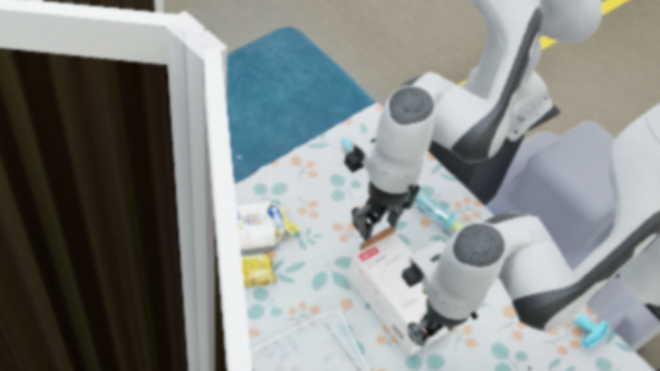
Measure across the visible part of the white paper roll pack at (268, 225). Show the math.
Physical size: about 9.2 cm
Endpoints: (265, 203), (271, 246)
Apparent size = sqrt((271 - 265)^2 + (246 - 203)^2) = 43 px
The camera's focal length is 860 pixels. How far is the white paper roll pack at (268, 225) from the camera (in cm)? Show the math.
Depth = focal length * physical size / apparent size = 860 * 9.2 / 43 = 184.0 cm
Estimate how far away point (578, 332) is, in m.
1.645
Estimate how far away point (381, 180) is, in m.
1.430
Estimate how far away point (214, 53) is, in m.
0.635
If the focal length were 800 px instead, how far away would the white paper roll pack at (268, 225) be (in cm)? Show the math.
Depth = focal length * physical size / apparent size = 800 * 9.2 / 43 = 171.2 cm
